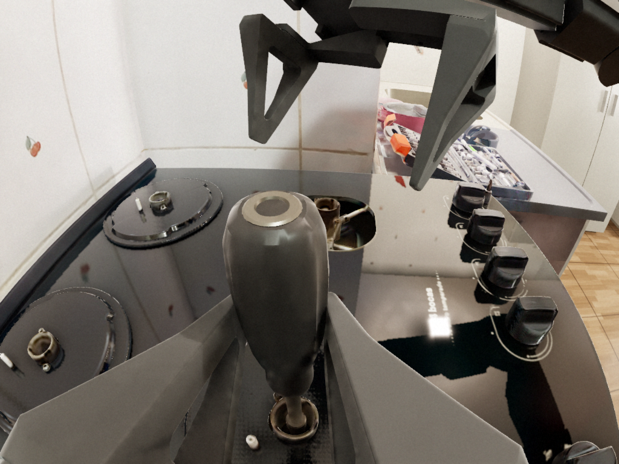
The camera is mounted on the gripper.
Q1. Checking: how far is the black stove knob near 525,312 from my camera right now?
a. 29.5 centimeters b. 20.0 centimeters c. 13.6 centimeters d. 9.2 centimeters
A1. b.

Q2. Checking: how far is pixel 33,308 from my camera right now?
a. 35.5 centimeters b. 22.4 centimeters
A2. b.

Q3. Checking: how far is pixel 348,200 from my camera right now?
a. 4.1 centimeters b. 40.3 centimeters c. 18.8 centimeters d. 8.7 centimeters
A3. b.

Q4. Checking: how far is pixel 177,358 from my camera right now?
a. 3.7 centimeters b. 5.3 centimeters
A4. b.

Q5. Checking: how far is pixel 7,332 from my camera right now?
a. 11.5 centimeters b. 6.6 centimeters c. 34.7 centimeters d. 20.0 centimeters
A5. d.

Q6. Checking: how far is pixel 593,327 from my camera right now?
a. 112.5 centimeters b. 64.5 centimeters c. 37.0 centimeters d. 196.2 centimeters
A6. a.

